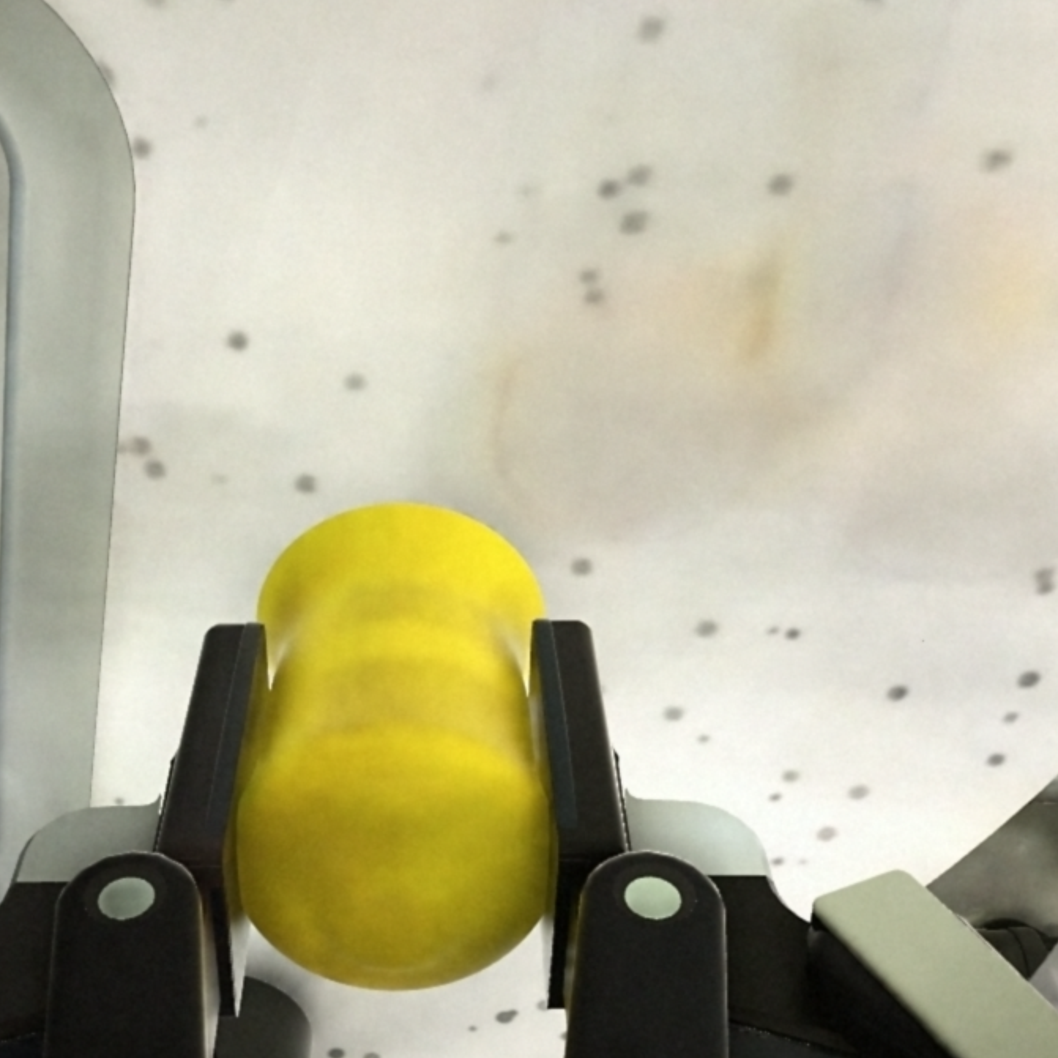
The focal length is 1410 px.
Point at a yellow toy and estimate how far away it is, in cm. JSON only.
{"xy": [447, 803], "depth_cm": 12.7}
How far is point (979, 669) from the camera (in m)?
0.211
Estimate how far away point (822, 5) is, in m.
0.163
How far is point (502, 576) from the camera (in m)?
0.162
